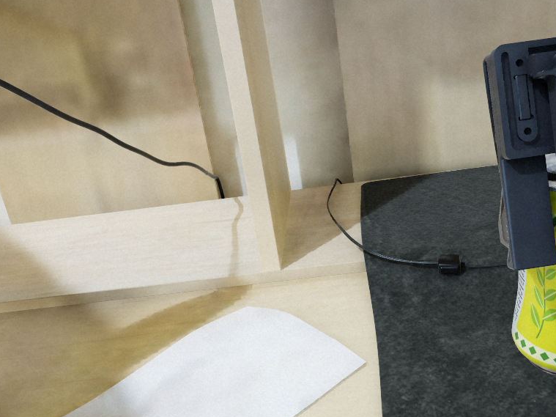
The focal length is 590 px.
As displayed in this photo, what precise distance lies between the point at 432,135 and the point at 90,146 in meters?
0.465

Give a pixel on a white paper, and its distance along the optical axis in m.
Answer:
[209,388], 0.472 m

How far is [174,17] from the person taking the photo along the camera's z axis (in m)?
0.756

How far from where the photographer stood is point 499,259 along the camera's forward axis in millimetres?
558

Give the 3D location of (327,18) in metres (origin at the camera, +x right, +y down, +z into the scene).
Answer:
(0.065, -0.252, 0.786)

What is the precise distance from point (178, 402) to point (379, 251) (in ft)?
0.822

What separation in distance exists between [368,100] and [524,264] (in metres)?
0.539

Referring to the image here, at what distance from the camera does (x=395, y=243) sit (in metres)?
0.612

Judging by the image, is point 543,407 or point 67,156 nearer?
point 543,407

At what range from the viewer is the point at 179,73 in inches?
30.79

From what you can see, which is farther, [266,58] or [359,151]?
[359,151]

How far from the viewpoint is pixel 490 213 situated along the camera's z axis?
0.647m

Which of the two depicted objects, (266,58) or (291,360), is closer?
(291,360)

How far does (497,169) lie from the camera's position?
0.772 meters

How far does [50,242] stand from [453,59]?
0.570 metres

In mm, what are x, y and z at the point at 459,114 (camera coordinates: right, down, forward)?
(241, -125, 776)

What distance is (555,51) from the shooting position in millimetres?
242

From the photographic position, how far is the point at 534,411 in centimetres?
38.7
